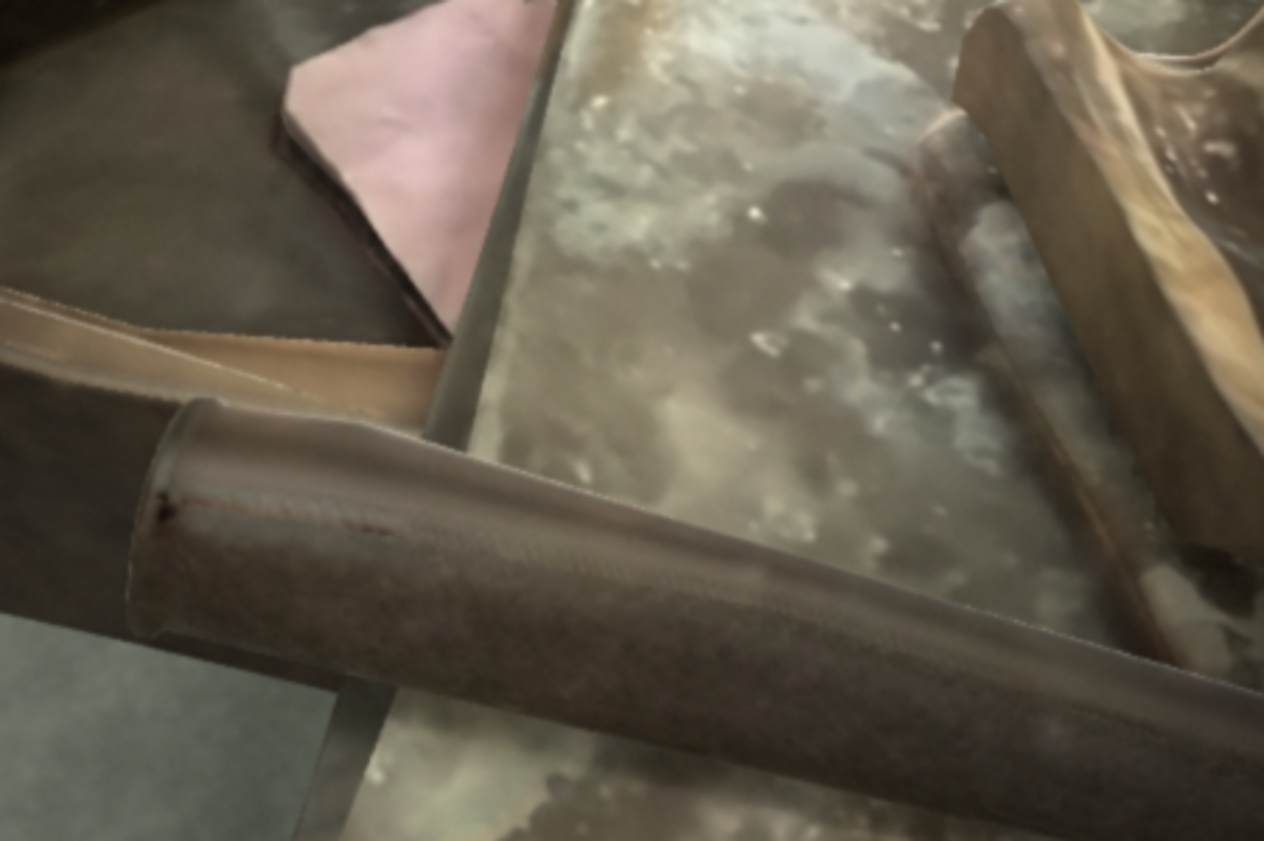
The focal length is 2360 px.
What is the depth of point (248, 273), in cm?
47.5
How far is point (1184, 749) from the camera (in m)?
0.252
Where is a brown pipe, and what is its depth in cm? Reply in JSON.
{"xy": [424, 606], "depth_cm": 26.8}
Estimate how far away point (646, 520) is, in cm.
26.9
